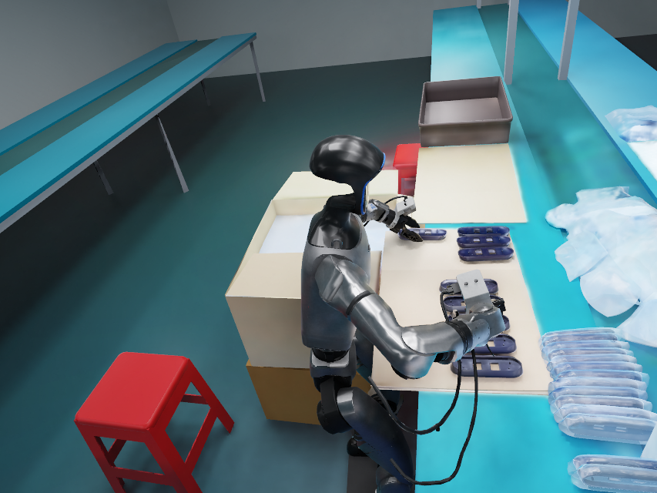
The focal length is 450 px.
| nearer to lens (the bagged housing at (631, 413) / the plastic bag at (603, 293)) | the bagged housing |
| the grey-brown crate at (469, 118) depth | 2.18 m |
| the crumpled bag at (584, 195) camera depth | 1.49 m |
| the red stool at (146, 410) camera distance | 1.42 m |
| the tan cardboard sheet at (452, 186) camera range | 1.69 m |
